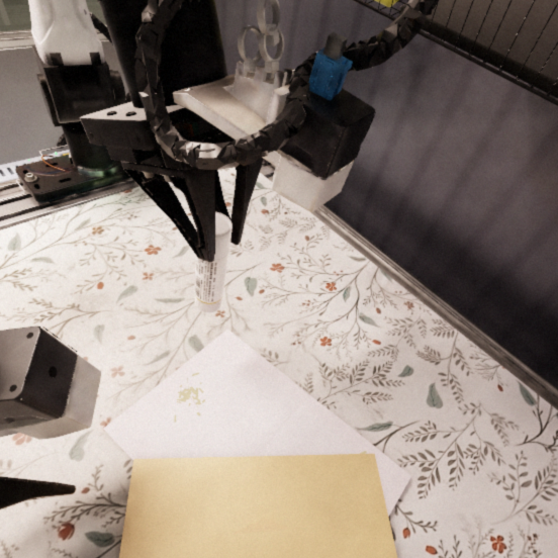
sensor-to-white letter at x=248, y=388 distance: 36.0 cm.
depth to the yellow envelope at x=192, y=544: 25.4 cm.
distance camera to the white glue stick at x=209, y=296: 31.5 cm.
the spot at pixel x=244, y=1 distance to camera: 66.9 cm.
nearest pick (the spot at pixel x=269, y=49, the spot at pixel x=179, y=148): The spot at pixel x=179, y=148.
